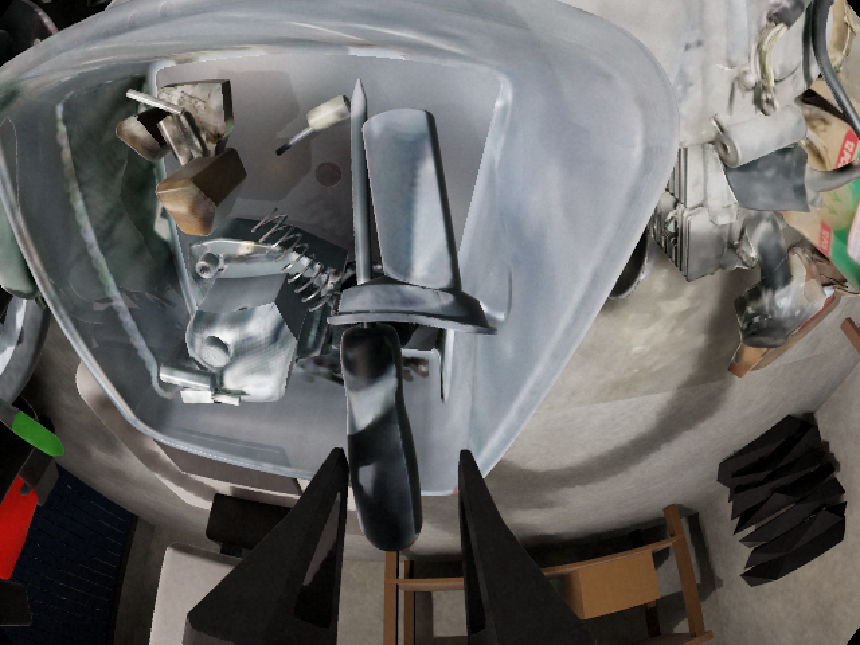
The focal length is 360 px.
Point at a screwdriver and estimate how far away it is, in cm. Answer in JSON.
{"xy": [380, 387], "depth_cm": 10.8}
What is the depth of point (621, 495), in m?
1.171
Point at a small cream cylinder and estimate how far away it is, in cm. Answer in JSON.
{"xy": [317, 120], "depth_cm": 9.8}
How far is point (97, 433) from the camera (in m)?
0.871
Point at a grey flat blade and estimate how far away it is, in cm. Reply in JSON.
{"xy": [418, 212], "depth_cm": 9.1}
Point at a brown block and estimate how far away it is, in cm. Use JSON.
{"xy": [210, 191], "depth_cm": 8.6}
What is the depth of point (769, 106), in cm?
12.3
